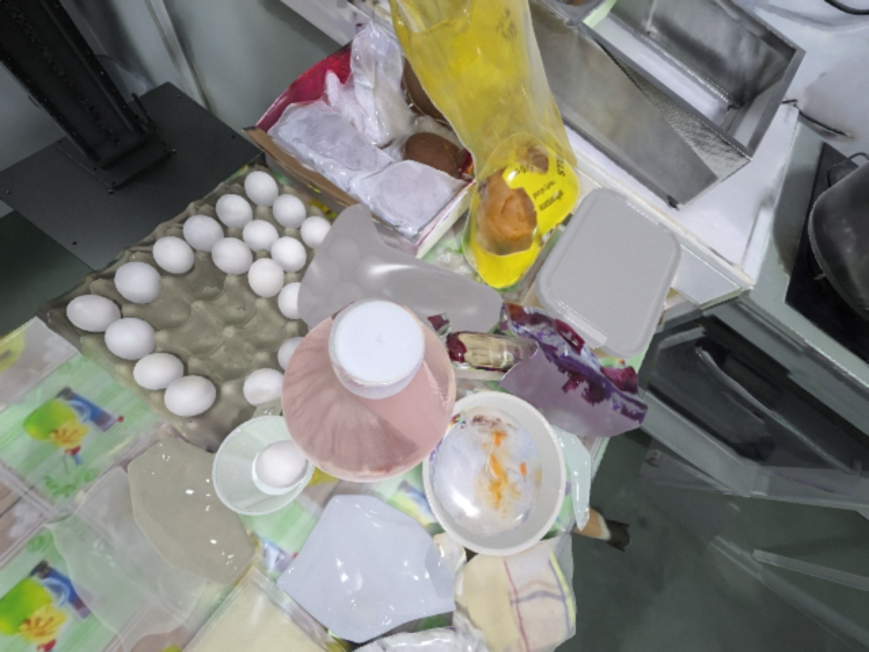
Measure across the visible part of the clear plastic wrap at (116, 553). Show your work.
True size: about 15.3 cm
Edges: (80, 504), (172, 630)
Apparent size = sqrt((172 - 80)^2 + (630 - 504)^2) = 156 px
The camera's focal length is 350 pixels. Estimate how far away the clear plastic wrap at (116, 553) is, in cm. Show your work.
Depth = focal length * true size / apparent size = 350 * 15.3 / 156 = 34.3 cm
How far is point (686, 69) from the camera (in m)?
0.644
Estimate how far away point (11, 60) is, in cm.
61.6
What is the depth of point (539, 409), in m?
0.454
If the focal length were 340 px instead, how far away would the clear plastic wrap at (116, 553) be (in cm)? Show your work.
Depth = focal length * true size / apparent size = 340 * 15.3 / 156 = 33.3 cm
